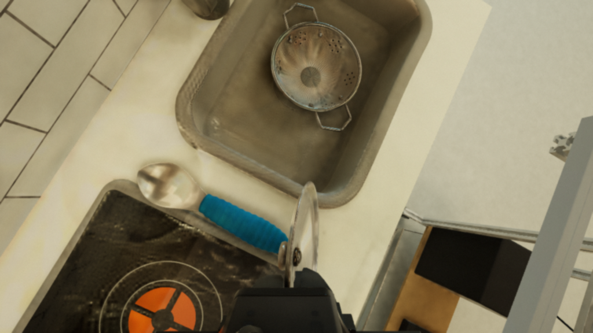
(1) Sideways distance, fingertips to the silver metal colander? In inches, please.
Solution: 0.8 in right
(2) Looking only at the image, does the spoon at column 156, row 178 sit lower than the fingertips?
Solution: no
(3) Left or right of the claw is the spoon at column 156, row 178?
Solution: left
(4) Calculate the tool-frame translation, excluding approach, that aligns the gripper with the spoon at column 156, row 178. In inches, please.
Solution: 4.4 in left, 1.5 in up
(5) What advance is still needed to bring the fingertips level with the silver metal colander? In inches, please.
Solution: about 8.7 in
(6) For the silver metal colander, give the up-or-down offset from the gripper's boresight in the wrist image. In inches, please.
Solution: 6.4 in up
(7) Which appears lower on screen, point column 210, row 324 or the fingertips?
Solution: point column 210, row 324
